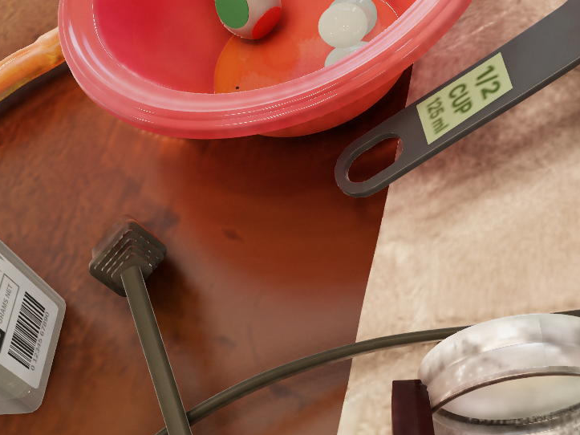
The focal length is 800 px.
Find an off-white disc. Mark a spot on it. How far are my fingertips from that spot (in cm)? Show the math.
Where the fingertips would meet: at (519, 419), depth: about 17.0 cm
Off-white disc: at (345, 30), depth: about 28.0 cm
Ahead = object depth - fingertip depth = 28.0 - 17.0 = 11.0 cm
Right of the fingertips: about -4.3 cm
Down from the fingertips: about -12.0 cm
Total distance = sqrt(ahead^2 + right^2 + down^2) = sqrt(11.0^2 + (-4.3)^2 + (-12.0)^2) = 16.8 cm
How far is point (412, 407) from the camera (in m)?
0.15
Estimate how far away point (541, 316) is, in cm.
15.0
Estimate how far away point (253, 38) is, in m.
0.30
